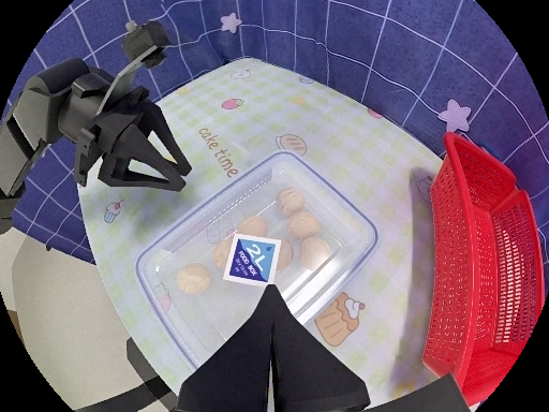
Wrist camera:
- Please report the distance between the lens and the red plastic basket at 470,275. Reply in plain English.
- Looks like 4.4 inches.
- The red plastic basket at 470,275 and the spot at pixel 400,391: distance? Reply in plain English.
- Estimated: 7.1 inches.
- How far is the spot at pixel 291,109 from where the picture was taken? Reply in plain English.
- Depth: 14.1 inches.
